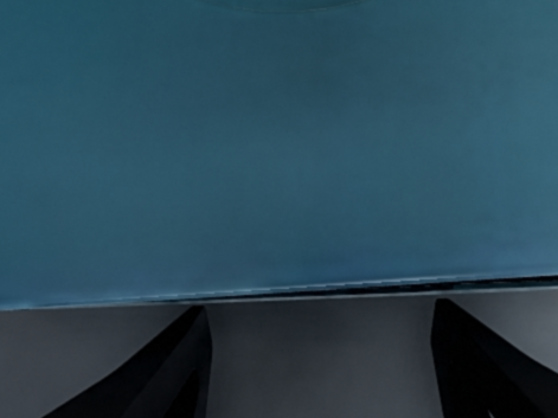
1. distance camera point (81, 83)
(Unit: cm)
7.5
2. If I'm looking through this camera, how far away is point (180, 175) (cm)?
7.2
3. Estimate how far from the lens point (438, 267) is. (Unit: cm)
6.7
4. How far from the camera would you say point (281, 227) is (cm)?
6.9
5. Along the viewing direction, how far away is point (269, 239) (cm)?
6.9
